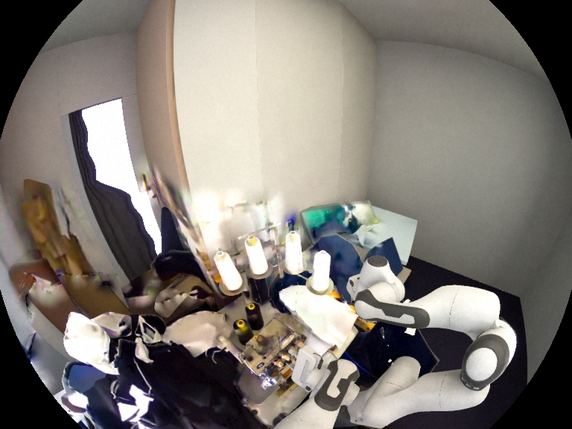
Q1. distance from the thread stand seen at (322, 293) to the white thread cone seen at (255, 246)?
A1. 14.2 inches

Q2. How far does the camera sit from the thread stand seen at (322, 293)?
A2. The depth is 33.5 inches.

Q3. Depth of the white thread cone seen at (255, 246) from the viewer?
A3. The white thread cone seen at (255, 246) sits about 32.8 inches away.

